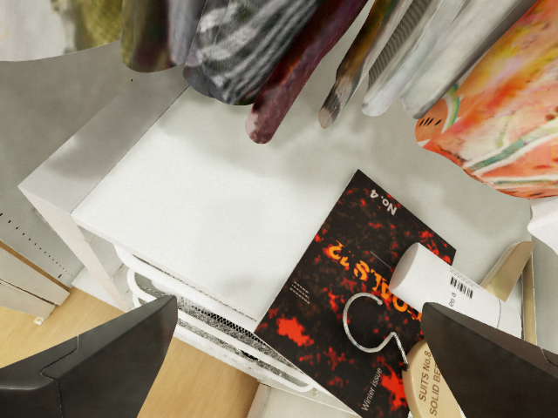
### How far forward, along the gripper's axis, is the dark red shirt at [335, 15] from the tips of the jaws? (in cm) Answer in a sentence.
Moving straight along its axis, the tool tip reaches the level of the dark red shirt at [335, 15] after 3.6 cm.

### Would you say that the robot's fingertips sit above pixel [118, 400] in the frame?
Yes.

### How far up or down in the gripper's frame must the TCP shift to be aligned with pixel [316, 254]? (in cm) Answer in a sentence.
For the arm to point straight at pixel [316, 254], its up/down shift in gripper coordinates is 3.9 cm down.

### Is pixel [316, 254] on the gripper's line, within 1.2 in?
No

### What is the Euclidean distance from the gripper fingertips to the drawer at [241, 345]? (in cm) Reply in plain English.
Straight-line range from the fingertips to the drawer at [241, 345]: 40.0 cm.

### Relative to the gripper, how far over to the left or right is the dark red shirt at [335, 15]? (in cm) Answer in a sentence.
Relative to the jaws, the side-to-side position of the dark red shirt at [335, 15] is 1.5 cm right.

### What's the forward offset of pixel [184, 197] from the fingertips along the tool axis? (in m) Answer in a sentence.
Measured along the approach axis, the fingertips are short of pixel [184, 197] by 0.150 m.

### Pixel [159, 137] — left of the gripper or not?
Yes

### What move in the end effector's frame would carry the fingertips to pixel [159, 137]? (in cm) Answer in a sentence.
In the end effector's own frame, reaching pixel [159, 137] takes a move of 11.1 cm left, 6.3 cm up and 17.4 cm forward.

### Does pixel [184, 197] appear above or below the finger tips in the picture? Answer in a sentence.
Pixel [184, 197] appears above the finger tips in the picture.

